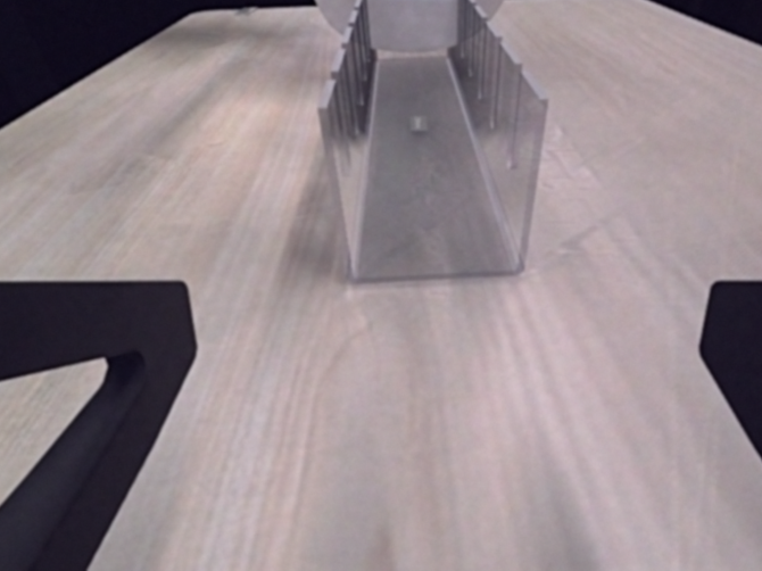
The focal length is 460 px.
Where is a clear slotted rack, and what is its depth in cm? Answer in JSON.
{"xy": [412, 174], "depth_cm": 23.5}
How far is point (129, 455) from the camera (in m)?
0.063
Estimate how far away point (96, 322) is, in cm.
5.7
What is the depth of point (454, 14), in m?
0.318
